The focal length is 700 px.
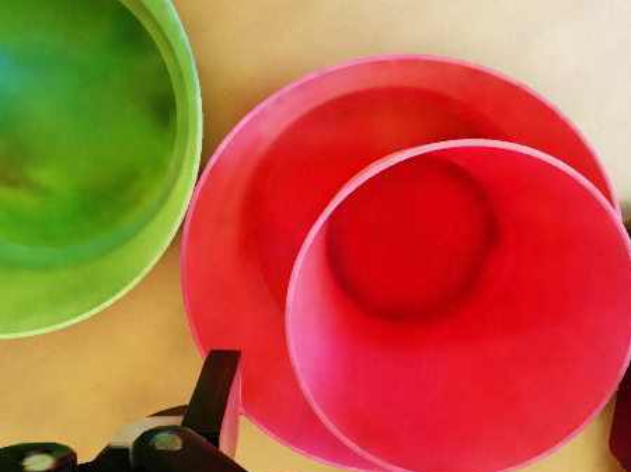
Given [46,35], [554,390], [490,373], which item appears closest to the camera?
[554,390]

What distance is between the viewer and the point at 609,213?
0.142 metres

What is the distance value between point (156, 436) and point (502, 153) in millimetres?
103

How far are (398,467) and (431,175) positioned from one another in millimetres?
98

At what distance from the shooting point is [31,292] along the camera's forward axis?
20.9 cm

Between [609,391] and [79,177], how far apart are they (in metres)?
0.166

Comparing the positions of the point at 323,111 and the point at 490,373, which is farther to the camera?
the point at 323,111

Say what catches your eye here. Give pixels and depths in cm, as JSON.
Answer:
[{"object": "red cup", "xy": [439, 377], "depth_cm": 19.7}]

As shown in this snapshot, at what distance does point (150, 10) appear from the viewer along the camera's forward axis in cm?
20.6

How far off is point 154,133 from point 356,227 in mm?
71

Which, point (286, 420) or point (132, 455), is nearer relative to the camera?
point (132, 455)

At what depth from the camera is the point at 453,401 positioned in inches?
7.30

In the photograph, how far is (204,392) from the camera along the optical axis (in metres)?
0.132

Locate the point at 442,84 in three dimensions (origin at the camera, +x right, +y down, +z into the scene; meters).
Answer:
(0.036, -0.044, 0.201)

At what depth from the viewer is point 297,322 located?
0.534 feet

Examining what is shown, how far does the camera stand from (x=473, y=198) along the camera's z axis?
224mm

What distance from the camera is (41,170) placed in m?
0.224

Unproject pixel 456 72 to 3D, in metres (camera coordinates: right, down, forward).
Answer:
(0.037, -0.043, 0.183)
